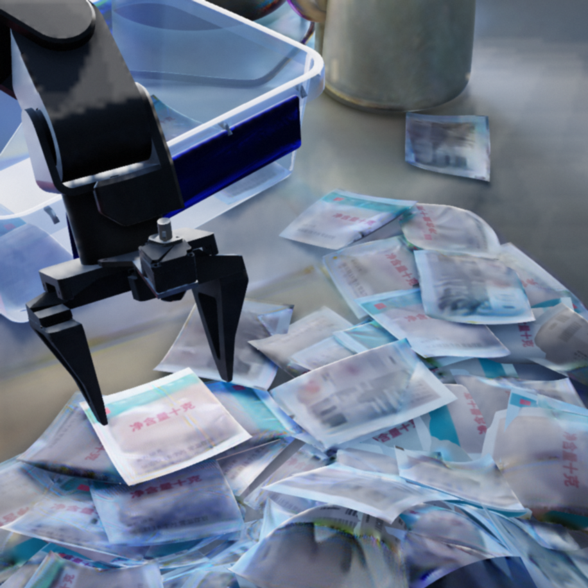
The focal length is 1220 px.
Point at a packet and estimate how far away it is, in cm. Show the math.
Location: (454, 156)
Edges: (405, 144), (490, 148)
Span in the image = sqrt((490 - 405)**2 + (148 - 144)**2) = 85 px
True span ~ 8.2 cm
Distance = focal length * true span / span in the image = 1220 * 8.2 / 85 = 117.7 cm
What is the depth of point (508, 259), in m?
1.005
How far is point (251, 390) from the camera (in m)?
0.867
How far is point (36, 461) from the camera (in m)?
0.794
